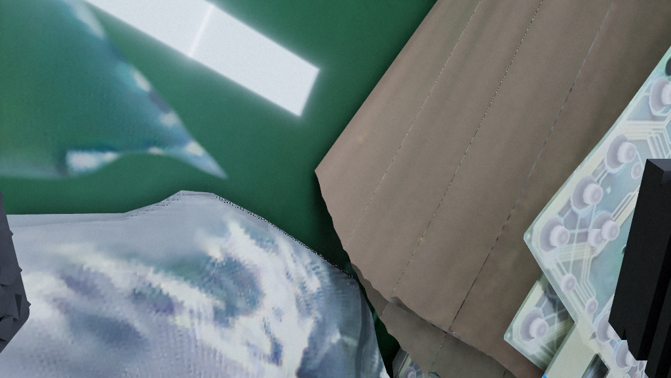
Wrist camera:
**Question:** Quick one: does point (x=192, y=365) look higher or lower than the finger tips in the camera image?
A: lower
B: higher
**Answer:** A

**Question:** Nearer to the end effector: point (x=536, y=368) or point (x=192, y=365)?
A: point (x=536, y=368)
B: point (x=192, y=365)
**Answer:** A

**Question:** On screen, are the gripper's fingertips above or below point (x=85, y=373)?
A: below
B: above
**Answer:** B

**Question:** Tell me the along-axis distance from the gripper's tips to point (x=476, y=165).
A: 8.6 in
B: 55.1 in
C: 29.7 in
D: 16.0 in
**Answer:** A

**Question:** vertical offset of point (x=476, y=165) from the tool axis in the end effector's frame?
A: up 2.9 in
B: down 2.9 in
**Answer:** B

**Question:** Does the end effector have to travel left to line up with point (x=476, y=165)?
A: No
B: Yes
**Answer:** A

